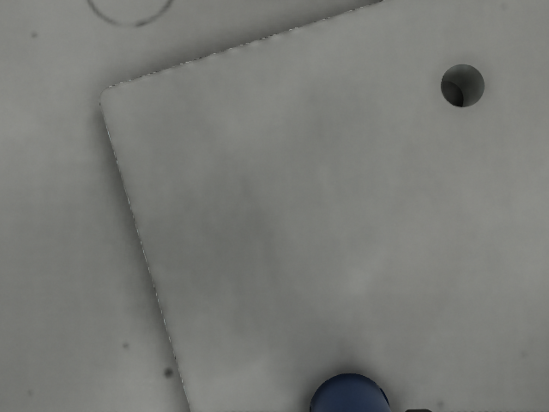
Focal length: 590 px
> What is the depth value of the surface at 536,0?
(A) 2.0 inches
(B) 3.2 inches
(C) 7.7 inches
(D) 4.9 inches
D
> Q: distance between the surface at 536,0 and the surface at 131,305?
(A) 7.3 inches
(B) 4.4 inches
B
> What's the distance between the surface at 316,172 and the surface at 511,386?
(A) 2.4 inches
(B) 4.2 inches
A
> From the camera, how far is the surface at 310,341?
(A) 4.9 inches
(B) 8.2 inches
A
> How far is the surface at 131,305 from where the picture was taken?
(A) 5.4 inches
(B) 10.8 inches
A
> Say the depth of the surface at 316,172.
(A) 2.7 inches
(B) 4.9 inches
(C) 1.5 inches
B
